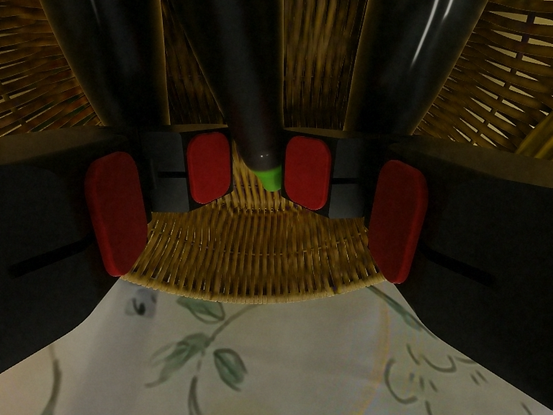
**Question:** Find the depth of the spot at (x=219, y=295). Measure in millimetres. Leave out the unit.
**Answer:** 184

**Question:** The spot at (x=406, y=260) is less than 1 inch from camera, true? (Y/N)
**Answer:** N

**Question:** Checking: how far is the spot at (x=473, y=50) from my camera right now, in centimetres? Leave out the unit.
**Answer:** 12.5

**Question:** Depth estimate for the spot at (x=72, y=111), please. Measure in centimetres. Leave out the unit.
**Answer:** 15.1

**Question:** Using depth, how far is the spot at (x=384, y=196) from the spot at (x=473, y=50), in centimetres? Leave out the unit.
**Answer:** 10.7

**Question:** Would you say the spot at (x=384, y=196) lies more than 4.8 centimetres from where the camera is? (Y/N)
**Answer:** Y

